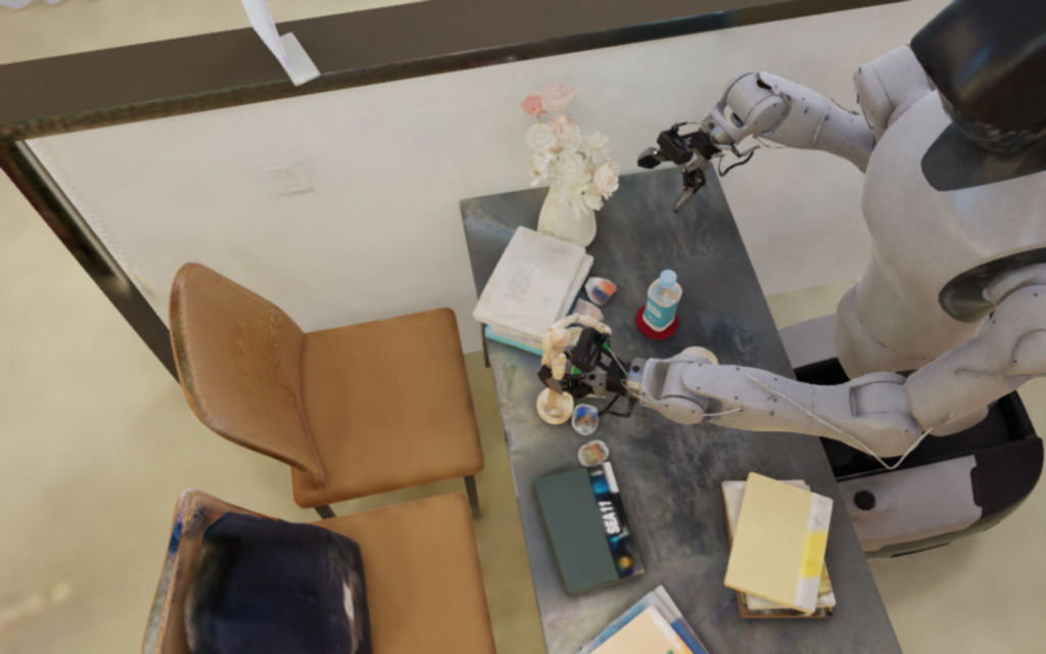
<question>Teleop here, how wide is the pale yellow book at <767, 512> so I can set the jaws (metres)? Tell me briefly.</question>
<answer>Probably around 0.16 metres.</answer>
<question>Tell which is farther away: the chair at <252, 381> or the pale yellow book at <767, 512>. Tell me briefly.</question>
<answer>The chair, it's more distant.</answer>
<question>the depth at the white book at <537, 264> (metres)? Tell me briefly.</question>
<answer>Roughly 1.72 metres.</answer>
<question>Which has more distance from the camera: the water bottle at <658, 314> or the wooden art mannequin at <555, 348>? Tell me briefly.</question>
<answer>The more distant is the water bottle.</answer>
